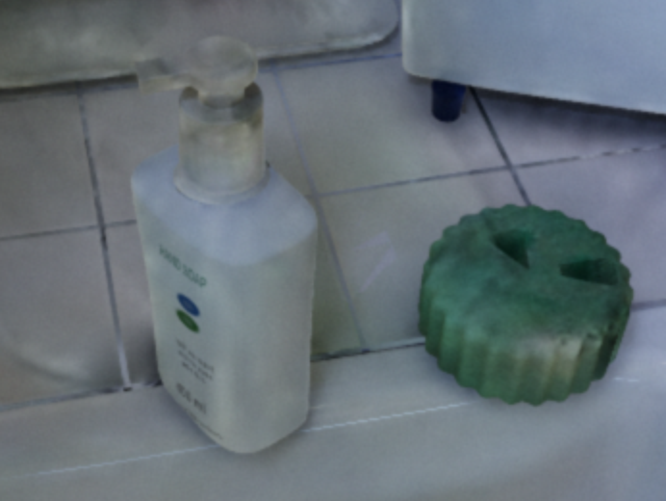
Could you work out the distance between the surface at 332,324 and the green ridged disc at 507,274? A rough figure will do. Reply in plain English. The green ridged disc at 507,274 lies at a distance from the surface at 332,324 of about 9 centimetres.
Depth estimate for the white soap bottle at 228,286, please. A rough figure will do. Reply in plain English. The z-distance from the camera to the white soap bottle at 228,286 is 49 centimetres.
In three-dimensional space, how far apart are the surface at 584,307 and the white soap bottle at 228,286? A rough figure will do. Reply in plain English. The surface at 584,307 and the white soap bottle at 228,286 sit about 18 centimetres from each other.
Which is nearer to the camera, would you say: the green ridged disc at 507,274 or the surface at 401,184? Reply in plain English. Looking at the green ridged disc at 507,274 and the surface at 401,184, what sits nearer the lens is the green ridged disc at 507,274.
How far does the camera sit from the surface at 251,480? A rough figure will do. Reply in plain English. Along the camera's viewing axis, the surface at 251,480 is 61 centimetres out.
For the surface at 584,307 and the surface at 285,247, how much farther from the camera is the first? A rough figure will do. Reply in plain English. Compared with the surface at 285,247, the surface at 584,307 is farther from the lens by 10 centimetres.
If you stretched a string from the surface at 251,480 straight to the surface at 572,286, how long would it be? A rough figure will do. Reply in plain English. The direct distance between the surface at 251,480 and the surface at 572,286 works out to 18 centimetres.
